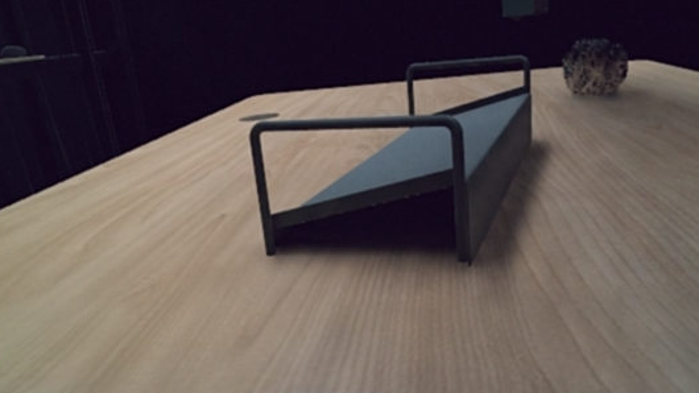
(1) Please determine how far apart pixel (226, 332) and the dark grey stand at (431, 154) are. (Unit: centimeters)
Solution: Somewhere around 14.9 cm.
(2) I need the actual distance from pixel (500, 344) to the dark bristly scourer at (583, 77), not the on-screen one. (Unit: centimeters)
Solution: Looks like 47.2 cm.
(3) How far off is the dark bristly scourer at (583, 77) from whoever took this picture (centimeters)?
Solution: Depth: 57.3 cm.
(4) Would pixel (5, 234) be more than 10 cm from the camera in this shot? Yes or no?
Solution: Yes.
(5) Of pixel (500, 344) and the dark grey stand at (431, 154), which lies nearer to the camera?
Solution: Pixel (500, 344) is closest.
(6) So which is further, pixel (499, 354) or pixel (226, 332)?
Solution: Pixel (226, 332) is farther.
(7) Is pixel (567, 66) at a shallower depth than pixel (210, 181)? Yes or no?
Solution: No.
(8) What depth would a depth sensor at the camera report for pixel (5, 73) (centimeters)?
Solution: About 128.4 cm from the camera.
